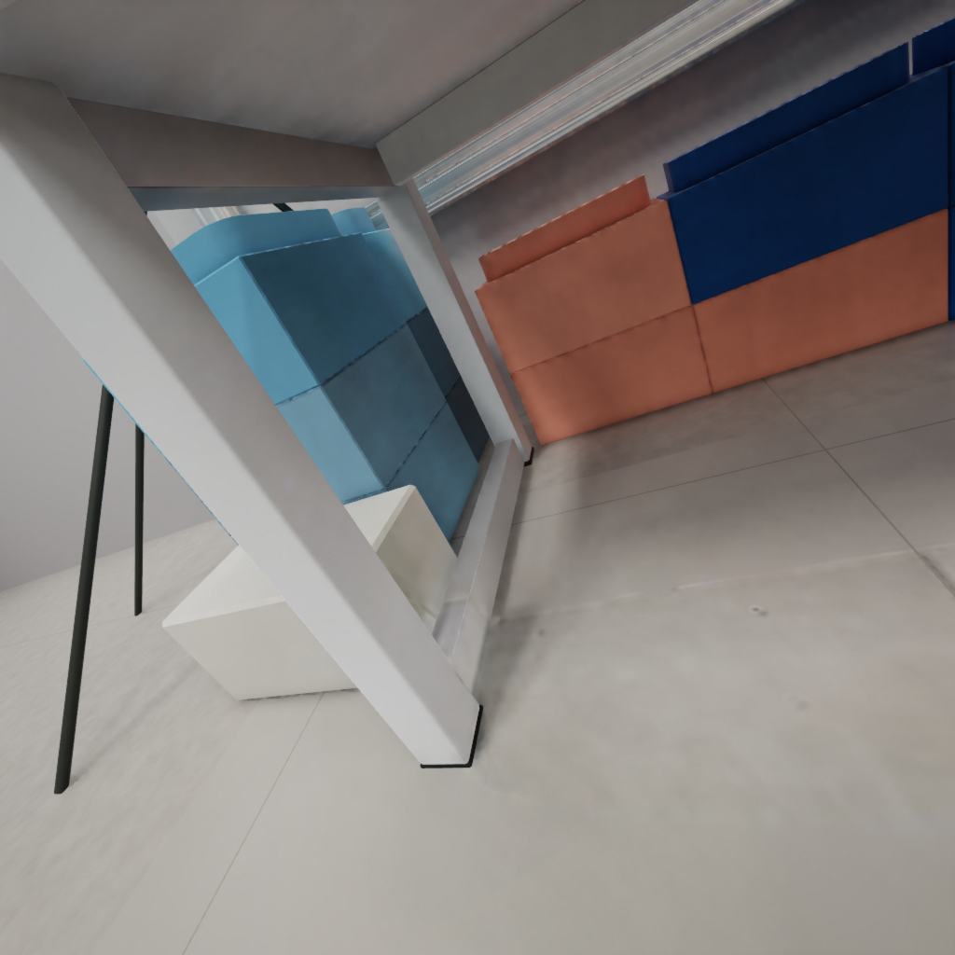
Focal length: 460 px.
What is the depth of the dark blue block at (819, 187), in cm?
57.5
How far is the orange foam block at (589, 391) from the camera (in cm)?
73.3
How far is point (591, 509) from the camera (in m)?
0.625
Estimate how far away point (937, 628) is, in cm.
32.5
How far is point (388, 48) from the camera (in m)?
0.371
